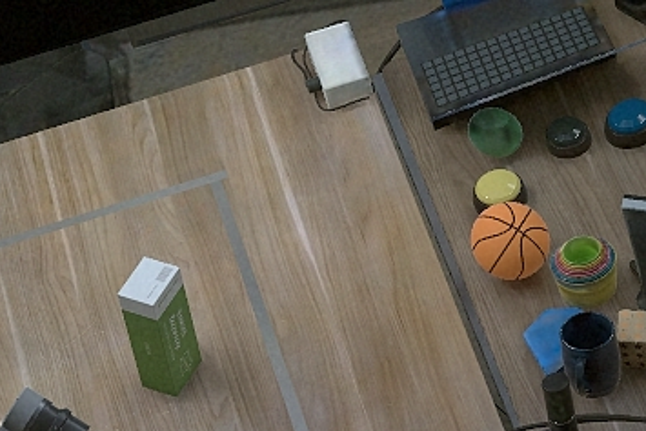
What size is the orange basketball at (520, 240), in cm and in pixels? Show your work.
Real size ≈ 11.1 cm
Edge pixels: (471, 240), (549, 240)
Size in the image = 549 - 471 = 78 px
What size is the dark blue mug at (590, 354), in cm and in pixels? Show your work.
Real size ≈ 12.0 cm
Edge pixels: (582, 313), (599, 397)
Size in the image = √((599 - 582)² + (397 - 313)²) = 86 px
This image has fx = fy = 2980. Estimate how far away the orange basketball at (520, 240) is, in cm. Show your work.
Depth = focal length · real size / size in the image = 2980 · 11.1 / 78 = 424.1 cm
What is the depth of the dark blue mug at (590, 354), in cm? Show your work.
Depth = focal length · real size / size in the image = 2980 · 12.0 / 86 = 415.8 cm
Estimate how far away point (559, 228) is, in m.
4.366
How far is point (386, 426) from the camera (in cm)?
411.0
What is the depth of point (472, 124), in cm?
445.7
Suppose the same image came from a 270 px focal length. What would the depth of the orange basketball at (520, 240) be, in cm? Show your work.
Depth = focal length · real size / size in the image = 270 · 11.1 / 78 = 38.4 cm
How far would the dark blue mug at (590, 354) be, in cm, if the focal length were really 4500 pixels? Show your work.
Depth = focal length · real size / size in the image = 4500 · 12.0 / 86 = 627.9 cm
